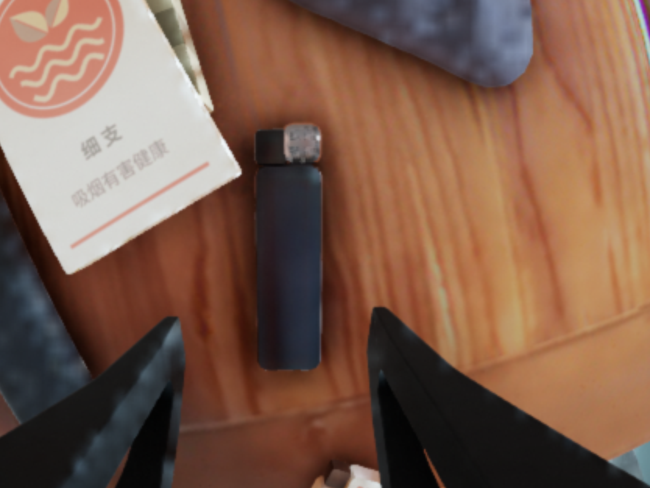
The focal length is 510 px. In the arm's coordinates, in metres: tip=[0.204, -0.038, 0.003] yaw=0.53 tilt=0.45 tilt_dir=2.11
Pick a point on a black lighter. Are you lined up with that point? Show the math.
Black lighter: pixel (279, 323)
Where the gripper would land: (277, 291)
Error right in the image ≈ 0.001 m
Error up in the image ≈ -0.011 m
Image right, in the arm's axes = (cos(yaw), sin(yaw)) = (cos(0.53), sin(0.53)) = (0.863, 0.506)
Image up, in the arm's axes = (-sin(yaw), cos(yaw)) = (-0.506, 0.863)
Move = error right · image right + error up · image up = 0.001 · (0.863, 0.506) + (-0.011) · (-0.506, 0.863) = (0.006, -0.009) m
New position = tip + move = (0.204, -0.038) + (0.006, -0.009) = (0.210, -0.047) m
Length of the move = √(0.006² + (-0.009)²) = 0.011 m
Lined up (within 0.02 m)? 0.011 < 0.02, so yes
